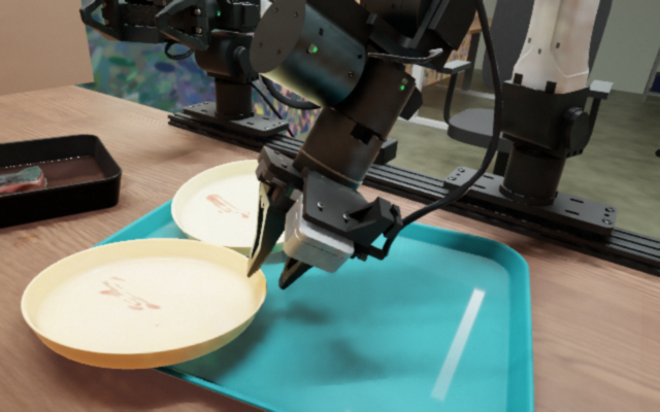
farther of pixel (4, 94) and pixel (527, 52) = pixel (4, 94)
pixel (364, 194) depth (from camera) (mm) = 655
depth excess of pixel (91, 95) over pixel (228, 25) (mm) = 333
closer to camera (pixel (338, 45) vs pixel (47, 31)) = pixel (338, 45)
